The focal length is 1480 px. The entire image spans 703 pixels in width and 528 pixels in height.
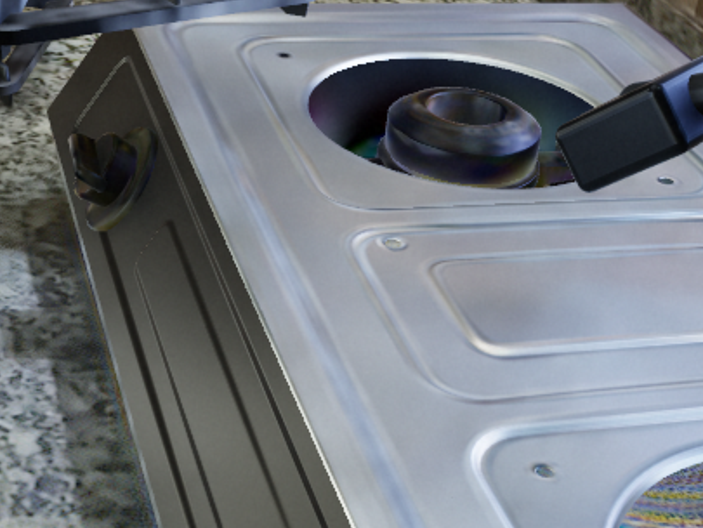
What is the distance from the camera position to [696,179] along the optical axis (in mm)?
717

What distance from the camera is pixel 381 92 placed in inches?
35.34

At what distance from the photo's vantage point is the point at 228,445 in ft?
1.756

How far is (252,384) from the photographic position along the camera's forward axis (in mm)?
542

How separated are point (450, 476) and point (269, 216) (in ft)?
0.601

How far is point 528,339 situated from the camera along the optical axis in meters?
0.570

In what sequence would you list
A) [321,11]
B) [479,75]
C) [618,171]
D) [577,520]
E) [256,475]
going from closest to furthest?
[618,171], [577,520], [256,475], [321,11], [479,75]

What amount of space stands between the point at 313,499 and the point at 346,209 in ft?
0.636

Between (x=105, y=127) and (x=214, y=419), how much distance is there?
0.858ft

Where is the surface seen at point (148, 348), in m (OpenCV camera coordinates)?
(-0.085, 0.035, 0.619)

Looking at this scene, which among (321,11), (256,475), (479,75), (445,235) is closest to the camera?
(256,475)

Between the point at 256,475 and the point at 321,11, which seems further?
the point at 321,11

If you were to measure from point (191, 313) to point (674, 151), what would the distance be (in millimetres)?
238

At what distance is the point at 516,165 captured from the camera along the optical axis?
0.733m

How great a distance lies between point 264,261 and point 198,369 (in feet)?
0.167

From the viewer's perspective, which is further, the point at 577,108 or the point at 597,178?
the point at 577,108

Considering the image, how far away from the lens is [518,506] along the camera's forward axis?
0.482m

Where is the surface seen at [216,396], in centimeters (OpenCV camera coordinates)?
(-5.1, 5.0, 55.7)

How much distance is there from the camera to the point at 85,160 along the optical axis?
697 millimetres

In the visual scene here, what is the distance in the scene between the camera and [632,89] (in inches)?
17.82

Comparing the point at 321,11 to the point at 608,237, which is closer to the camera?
the point at 608,237

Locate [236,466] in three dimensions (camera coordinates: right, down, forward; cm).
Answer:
(-4.0, 7.1, 52.5)

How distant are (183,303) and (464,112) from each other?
22.7 cm
